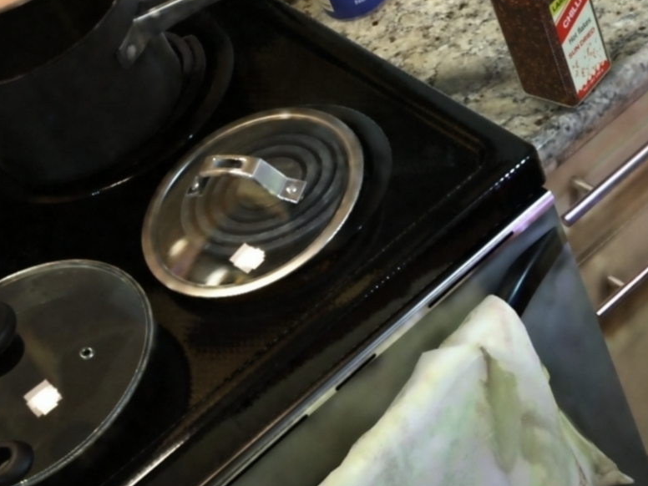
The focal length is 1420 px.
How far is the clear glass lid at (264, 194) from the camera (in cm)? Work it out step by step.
Real size ≈ 17.7 cm
Edge pixels: (151, 270), (354, 135)
Apparent size = √((354 - 151)² + (270 - 135)²) = 244 px
Distance from the camera = focal length · real size / apparent size = 1420 · 17.7 / 244 = 103.0 cm
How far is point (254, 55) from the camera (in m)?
1.196
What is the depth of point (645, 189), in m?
1.239
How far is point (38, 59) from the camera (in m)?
1.234
